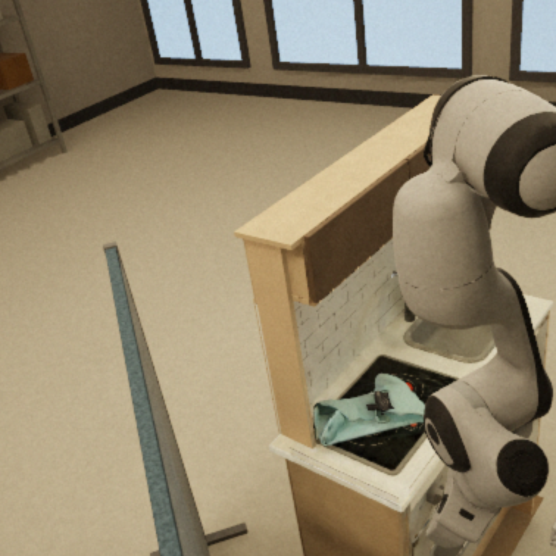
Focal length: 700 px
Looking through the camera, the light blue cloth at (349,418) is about 4ft away.
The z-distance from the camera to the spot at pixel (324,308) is 4ft.
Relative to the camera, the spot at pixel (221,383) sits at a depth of 8ft.
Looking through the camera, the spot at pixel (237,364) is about 9ft away.
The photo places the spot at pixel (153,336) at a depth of 9ft.
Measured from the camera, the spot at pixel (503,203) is 2ft away.
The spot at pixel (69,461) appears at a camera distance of 8ft.
